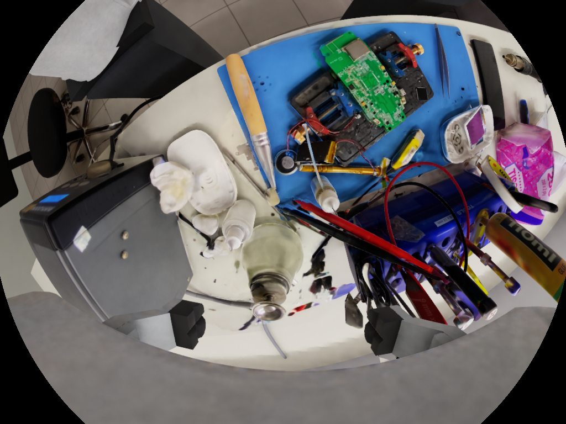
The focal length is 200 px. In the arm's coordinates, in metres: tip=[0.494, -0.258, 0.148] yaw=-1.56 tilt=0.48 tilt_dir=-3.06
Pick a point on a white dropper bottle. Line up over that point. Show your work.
White dropper bottle: pixel (237, 213)
Where the gripper would land: (283, 189)
Gap right in the picture ≈ -0.049 m
Gap up in the picture ≈ -0.013 m
Picture right, in the arm's axes = (cos(yaw), sin(yaw)) = (cos(-1.56), sin(-1.56)) = (0.011, -1.000)
Picture up, in the arm's axes = (-sin(yaw), cos(yaw)) = (1.000, 0.011)
Move = gap right * picture right + gap up * picture up = -0.049 * (0.011, -1.000) + (-0.013) * (1.000, 0.011) = (-0.014, 0.049) m
Goal = tip + move = (0.494, -0.258) + (-0.014, 0.049) = (0.480, -0.209) m
Length of the move = sqrt((-0.014)^2 + 0.049^2) = 0.051 m
Lined up before moving (within 0.02 m)? 0.051 >= 0.02, so no
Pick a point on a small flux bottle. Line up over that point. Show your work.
Small flux bottle: pixel (318, 181)
Where the gripper would land: (283, 189)
Gap right in the picture ≈ 0.036 m
Gap up in the picture ≈ 0.018 m
Picture right, in the arm's axes = (cos(yaw), sin(yaw)) = (cos(-1.56), sin(-1.56)) = (0.011, -1.000)
Picture up, in the arm's axes = (-sin(yaw), cos(yaw)) = (1.000, 0.011)
Move = gap right * picture right + gap up * picture up = 0.036 * (0.011, -1.000) + 0.018 * (1.000, 0.011) = (0.018, -0.036) m
Goal = tip + move = (0.494, -0.258) + (0.018, -0.036) = (0.512, -0.294) m
Length of the move = sqrt(0.018^2 + (-0.036)^2) = 0.040 m
Lined up before moving (within 0.02 m)? 0.040 >= 0.02, so no
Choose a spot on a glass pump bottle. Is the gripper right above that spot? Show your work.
Glass pump bottle: pixel (263, 244)
Where the gripper would land: (283, 189)
Gap right in the picture ≈ -0.022 m
Gap up in the picture ≈ -0.052 m
Picture right, in the arm's axes = (cos(yaw), sin(yaw)) = (cos(-1.56), sin(-1.56)) = (0.011, -1.000)
Picture up, in the arm's axes = (-sin(yaw), cos(yaw)) = (1.000, 0.011)
Move = gap right * picture right + gap up * picture up = -0.022 * (0.011, -1.000) + (-0.052) * (1.000, 0.011) = (-0.052, 0.021) m
Goal = tip + move = (0.494, -0.258) + (-0.052, 0.021) = (0.442, -0.237) m
Length of the move = sqrt((-0.052)^2 + 0.021^2) = 0.056 m
Lined up (within 0.02 m)? 0.056 >= 0.02, so no
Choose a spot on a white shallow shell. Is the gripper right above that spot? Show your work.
White shallow shell: pixel (213, 186)
Where the gripper would land: (283, 189)
Gap right in the picture ≈ -0.084 m
Gap up in the picture ≈ 0.006 m
Picture right, in the arm's axes = (cos(yaw), sin(yaw)) = (cos(-1.56), sin(-1.56)) = (0.011, -1.000)
Picture up, in the arm's axes = (-sin(yaw), cos(yaw)) = (1.000, 0.011)
Move = gap right * picture right + gap up * picture up = -0.084 * (0.011, -1.000) + 0.006 * (1.000, 0.011) = (0.005, 0.084) m
Goal = tip + move = (0.494, -0.258) + (0.005, 0.084) = (0.499, -0.174) m
Length of the move = sqrt(0.005^2 + 0.084^2) = 0.084 m
Lined up (within 0.02 m)? 0.084 >= 0.02, so no
